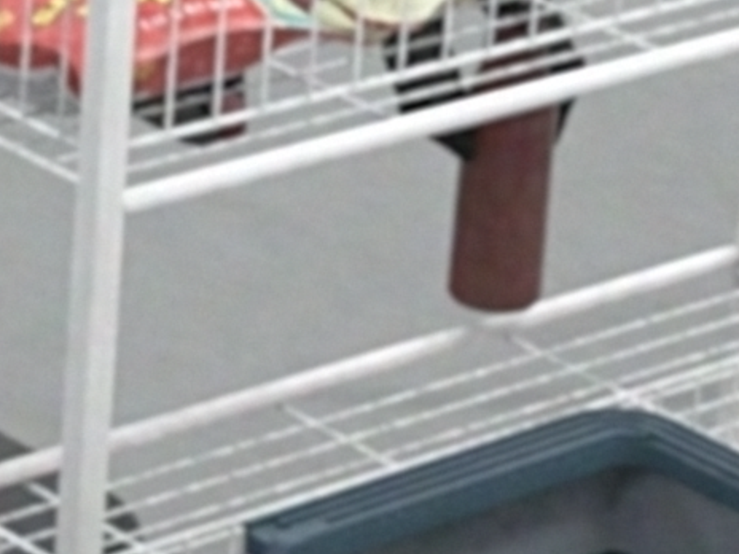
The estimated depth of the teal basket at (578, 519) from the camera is 1.7 m.
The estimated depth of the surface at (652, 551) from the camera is 1.7 m.
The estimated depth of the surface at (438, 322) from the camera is 4.4 m.
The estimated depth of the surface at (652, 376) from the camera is 4.3 m.
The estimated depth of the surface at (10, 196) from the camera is 4.6 m.
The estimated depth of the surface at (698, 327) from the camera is 4.4 m.
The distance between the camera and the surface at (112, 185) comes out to 2.2 m.
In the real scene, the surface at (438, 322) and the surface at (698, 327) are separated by 0.2 m, point to point.
